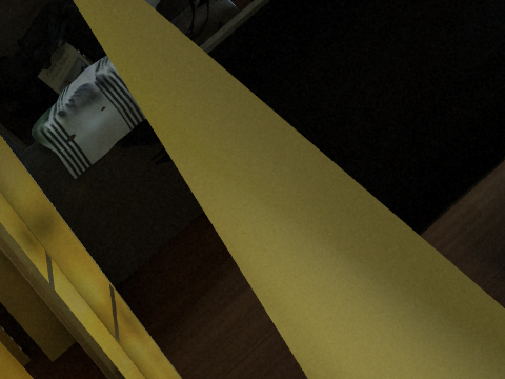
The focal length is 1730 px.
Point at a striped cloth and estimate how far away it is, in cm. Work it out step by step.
Location: (89, 134)
Opposite edges: (64, 89), (113, 145)
Size in pixels = √((113 - 64)² + (145 - 89)²) = 74 px
Actual size ≈ 19.4 cm
Depth = focal length × actual size / size in pixels = 1730 × 19.4 / 74 = 453.5 cm
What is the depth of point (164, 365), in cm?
334.3
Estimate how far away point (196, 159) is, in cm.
277.5
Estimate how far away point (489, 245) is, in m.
4.669
